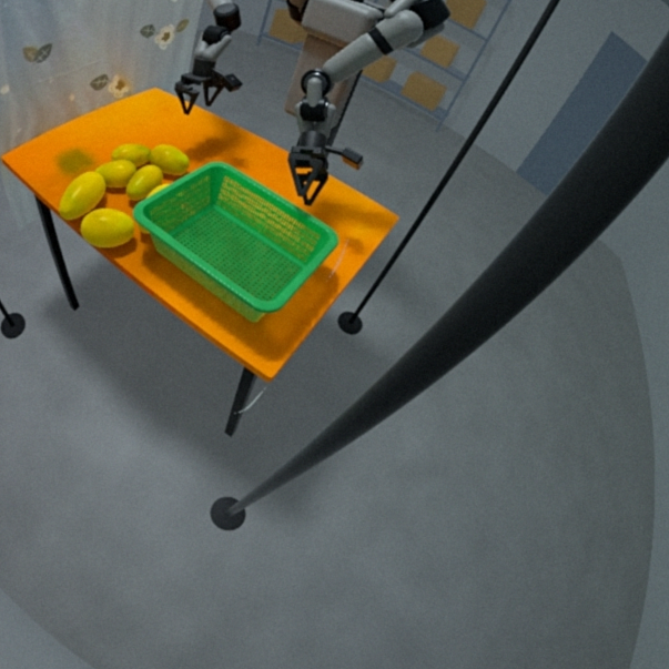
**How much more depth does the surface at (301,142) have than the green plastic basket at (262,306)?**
11.4 cm.

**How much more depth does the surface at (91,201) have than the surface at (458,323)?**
49.0 cm.

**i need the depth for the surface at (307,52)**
84.0 cm.

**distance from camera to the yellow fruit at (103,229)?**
59.0 cm.

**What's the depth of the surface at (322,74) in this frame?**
61.7 cm.

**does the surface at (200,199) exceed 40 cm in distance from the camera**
Yes.

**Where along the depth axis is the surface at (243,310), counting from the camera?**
65.7 cm.

